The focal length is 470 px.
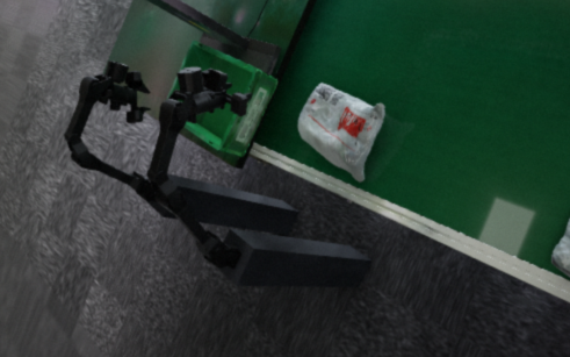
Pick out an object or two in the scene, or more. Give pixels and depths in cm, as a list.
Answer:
- white package (331, 113): 150.8 cm

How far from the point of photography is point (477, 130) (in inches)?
49.16

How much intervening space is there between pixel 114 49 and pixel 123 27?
122 mm

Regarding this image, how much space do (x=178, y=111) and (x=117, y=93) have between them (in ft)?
1.607

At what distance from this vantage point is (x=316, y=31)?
169.9 centimetres

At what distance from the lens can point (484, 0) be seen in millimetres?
1304

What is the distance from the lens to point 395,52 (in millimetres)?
1464

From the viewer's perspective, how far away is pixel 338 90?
62.31 inches

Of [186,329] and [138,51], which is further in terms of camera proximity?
[186,329]

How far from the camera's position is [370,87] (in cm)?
149.9

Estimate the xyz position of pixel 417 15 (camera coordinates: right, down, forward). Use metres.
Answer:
(0.412, -0.506, 1.438)

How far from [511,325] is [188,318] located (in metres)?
1.827

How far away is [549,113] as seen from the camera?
3.739 feet

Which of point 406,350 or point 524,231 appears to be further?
point 406,350

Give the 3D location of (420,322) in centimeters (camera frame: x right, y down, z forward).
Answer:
(57.4, 60.7, 198.9)

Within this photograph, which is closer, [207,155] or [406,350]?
[406,350]

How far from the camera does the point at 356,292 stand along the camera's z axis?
2204 mm

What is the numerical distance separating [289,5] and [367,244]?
44.76 inches
